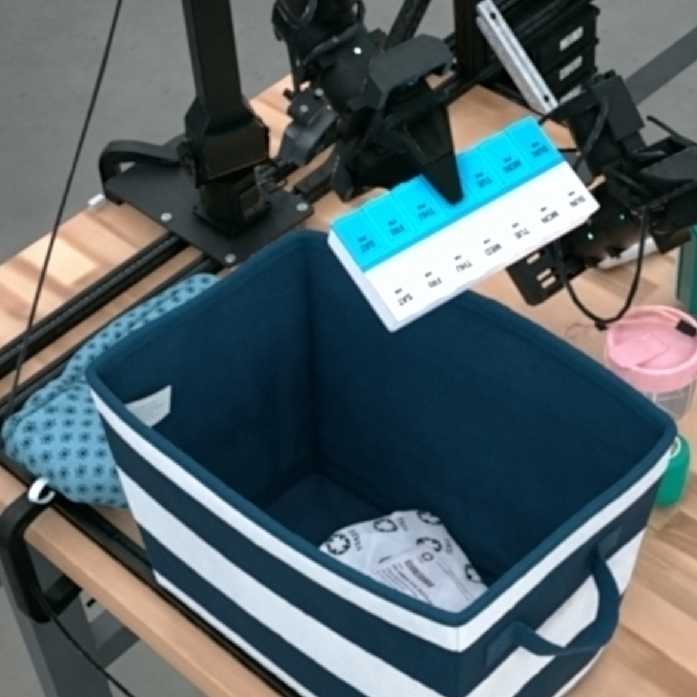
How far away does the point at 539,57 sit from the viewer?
2005 millimetres

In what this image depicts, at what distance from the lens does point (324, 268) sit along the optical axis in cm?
142.6

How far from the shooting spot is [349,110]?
1.211 meters

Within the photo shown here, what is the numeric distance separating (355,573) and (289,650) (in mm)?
203

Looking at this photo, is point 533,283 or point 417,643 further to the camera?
point 533,283

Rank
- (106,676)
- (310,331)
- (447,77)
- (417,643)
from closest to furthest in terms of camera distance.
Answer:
(417,643), (310,331), (106,676), (447,77)

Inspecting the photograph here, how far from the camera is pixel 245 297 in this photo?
1.394 metres

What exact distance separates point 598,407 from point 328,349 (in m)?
0.278

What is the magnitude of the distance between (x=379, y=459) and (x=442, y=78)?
64.2 cm

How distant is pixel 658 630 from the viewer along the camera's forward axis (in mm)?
1408

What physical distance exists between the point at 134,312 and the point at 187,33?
0.275 metres

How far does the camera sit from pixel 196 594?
1.394 meters

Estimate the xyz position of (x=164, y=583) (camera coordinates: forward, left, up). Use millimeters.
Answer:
(1440, 160, -204)

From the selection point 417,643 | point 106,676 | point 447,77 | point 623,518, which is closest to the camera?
point 417,643

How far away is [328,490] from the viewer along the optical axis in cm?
153.6

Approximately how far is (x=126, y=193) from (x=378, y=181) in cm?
64.0

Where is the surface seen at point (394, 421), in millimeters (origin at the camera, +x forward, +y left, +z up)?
(1460, -40, -65)

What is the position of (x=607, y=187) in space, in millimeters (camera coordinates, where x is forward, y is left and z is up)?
(1523, -237, 147)

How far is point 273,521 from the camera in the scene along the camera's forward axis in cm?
116.9

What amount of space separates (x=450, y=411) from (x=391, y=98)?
1.070 feet

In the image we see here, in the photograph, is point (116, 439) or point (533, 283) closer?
point (116, 439)

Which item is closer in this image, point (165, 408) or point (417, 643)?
point (417, 643)

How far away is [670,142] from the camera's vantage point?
1471 millimetres
